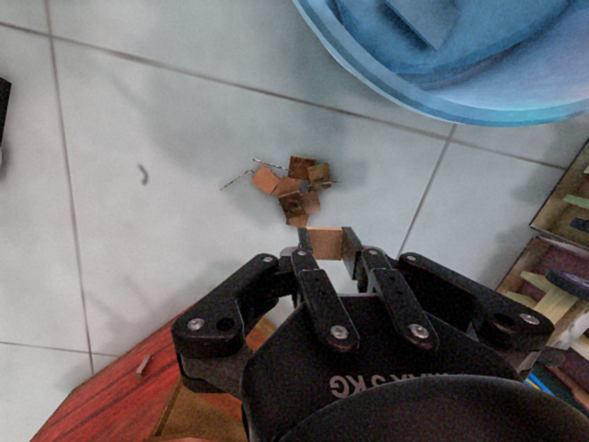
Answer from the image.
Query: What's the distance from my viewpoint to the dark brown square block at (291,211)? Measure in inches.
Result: 10.3
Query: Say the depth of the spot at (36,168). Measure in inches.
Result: 9.9
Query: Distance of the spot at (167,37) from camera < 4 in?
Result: No
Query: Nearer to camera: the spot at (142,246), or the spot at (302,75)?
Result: spot at (302,75)
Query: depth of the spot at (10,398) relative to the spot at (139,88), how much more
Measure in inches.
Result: 6.0
